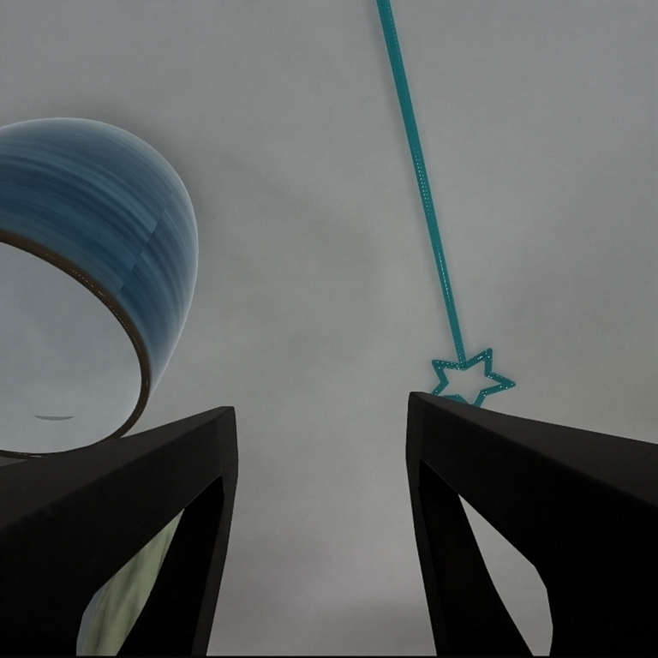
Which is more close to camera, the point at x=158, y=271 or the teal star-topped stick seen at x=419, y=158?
the point at x=158, y=271
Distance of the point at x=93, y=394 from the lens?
~0.180m
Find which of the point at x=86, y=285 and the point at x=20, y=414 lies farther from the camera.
the point at x=20, y=414
